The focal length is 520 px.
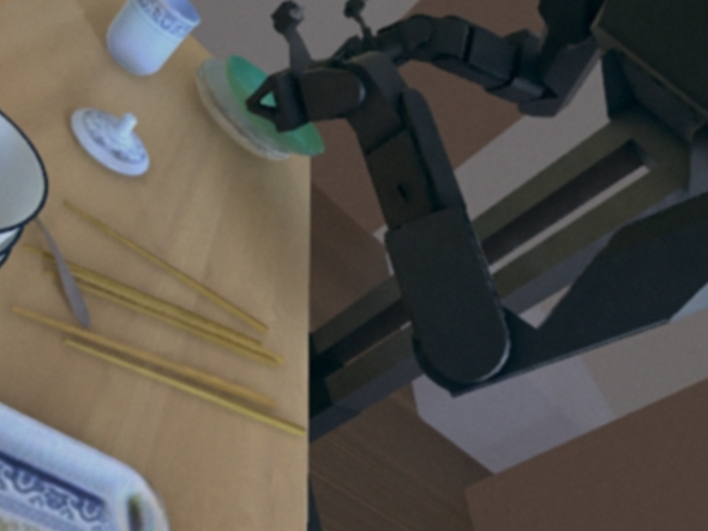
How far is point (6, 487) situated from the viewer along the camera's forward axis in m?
0.26

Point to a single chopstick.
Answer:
(239,405)

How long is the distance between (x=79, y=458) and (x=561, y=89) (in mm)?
970

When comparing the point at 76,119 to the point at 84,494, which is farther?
the point at 76,119

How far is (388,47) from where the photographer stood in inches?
35.71

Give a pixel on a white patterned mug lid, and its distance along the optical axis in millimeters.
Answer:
(96, 134), 485 millimeters

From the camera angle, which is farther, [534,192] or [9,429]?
[534,192]

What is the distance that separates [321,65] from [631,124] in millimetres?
410

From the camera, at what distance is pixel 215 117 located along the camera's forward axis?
0.75 metres

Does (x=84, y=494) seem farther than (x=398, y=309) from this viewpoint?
No

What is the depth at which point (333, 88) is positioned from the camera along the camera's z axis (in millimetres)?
585

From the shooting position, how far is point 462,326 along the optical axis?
50.7cm

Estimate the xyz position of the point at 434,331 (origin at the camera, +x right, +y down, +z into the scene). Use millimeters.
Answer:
(75, 63, 514)

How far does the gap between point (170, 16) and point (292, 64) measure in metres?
0.16

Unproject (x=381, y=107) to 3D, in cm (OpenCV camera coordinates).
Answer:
(2.8, -17.4, 57.9)

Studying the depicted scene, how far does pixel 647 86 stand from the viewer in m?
0.64

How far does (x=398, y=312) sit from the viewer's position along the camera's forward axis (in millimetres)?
870

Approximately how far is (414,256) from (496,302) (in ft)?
0.29

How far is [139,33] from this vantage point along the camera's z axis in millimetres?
613
